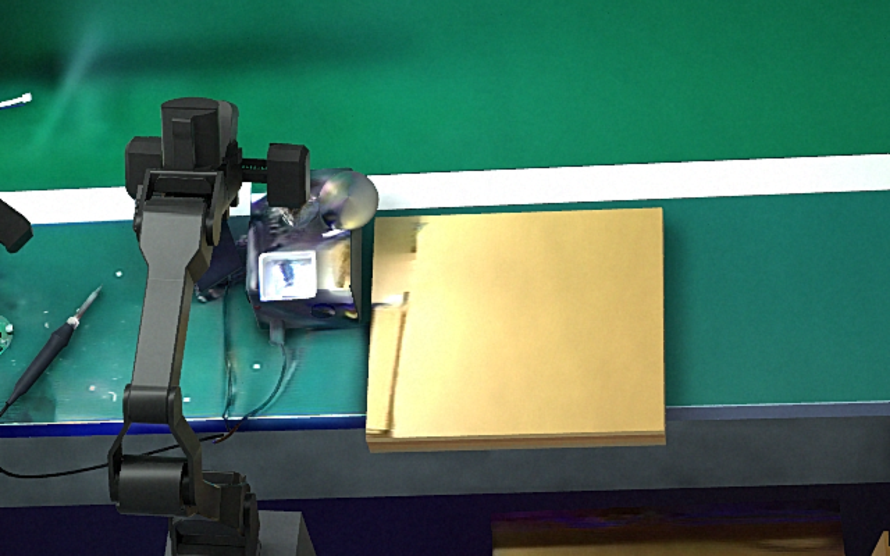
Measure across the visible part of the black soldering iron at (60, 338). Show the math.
Real size ~ 15.0 cm
Edges: (15, 401), (93, 292)
Apparent size = sqrt((93 - 15)**2 + (401 - 292)**2) = 134 px
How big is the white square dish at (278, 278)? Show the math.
Real size ~ 6.1 cm
Edges: (258, 275), (315, 275)
Apparent size = 315 - 258 = 57 px
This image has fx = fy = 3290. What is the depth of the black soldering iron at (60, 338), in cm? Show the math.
Distance = focal length * real size / apparent size = 3290 * 15.0 / 134 = 368.3 cm
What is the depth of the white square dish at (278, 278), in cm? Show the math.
Distance = focal length * real size / apparent size = 3290 * 6.1 / 57 = 352.1 cm
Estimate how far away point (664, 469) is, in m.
4.258
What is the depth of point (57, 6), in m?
3.847
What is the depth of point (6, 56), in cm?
382.0
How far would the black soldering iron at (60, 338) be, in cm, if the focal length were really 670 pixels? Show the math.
Distance = focal length * real size / apparent size = 670 * 15.0 / 134 = 75.0 cm
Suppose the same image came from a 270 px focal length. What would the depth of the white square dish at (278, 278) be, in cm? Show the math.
Distance = focal length * real size / apparent size = 270 * 6.1 / 57 = 28.9 cm
